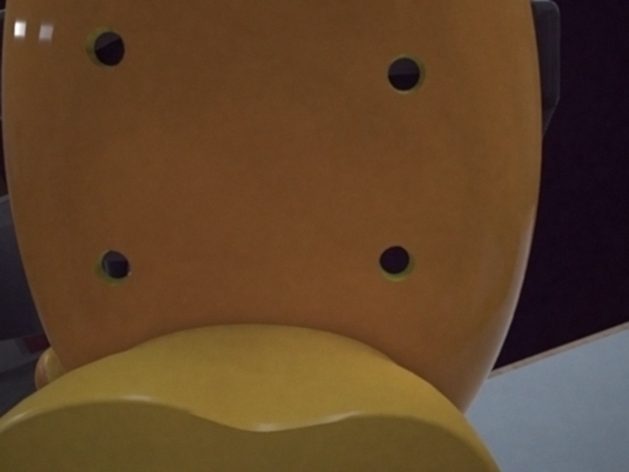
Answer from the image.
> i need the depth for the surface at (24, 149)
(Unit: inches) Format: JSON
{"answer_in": 2.6}
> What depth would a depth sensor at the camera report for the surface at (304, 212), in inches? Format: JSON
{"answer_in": 2.6}
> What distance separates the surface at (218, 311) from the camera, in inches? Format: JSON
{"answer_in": 2.7}
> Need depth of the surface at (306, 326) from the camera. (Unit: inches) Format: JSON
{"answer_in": 2.8}
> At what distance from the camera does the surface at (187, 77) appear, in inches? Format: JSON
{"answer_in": 2.5}
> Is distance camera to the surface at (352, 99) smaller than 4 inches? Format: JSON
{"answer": true}
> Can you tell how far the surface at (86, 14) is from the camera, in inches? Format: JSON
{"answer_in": 2.5}
